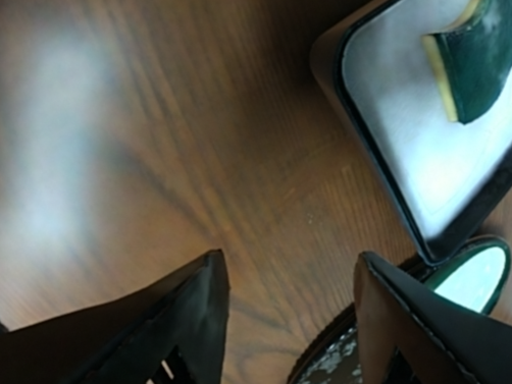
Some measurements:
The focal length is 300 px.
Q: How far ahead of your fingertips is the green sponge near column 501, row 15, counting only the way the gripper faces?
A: That'd be 11.0 cm.
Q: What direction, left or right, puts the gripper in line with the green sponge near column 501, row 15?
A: right
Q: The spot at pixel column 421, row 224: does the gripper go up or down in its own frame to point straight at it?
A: For pointing at the spot at pixel column 421, row 224, the required vertical shift in the tool frame is down.
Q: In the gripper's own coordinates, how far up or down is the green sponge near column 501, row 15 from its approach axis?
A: The gripper should go 9.3 cm up.
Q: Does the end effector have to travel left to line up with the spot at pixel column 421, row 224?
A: no
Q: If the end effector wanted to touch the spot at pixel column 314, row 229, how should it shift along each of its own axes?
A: Move 1.2 cm to the right, 5.4 cm down and 10.3 cm forward.
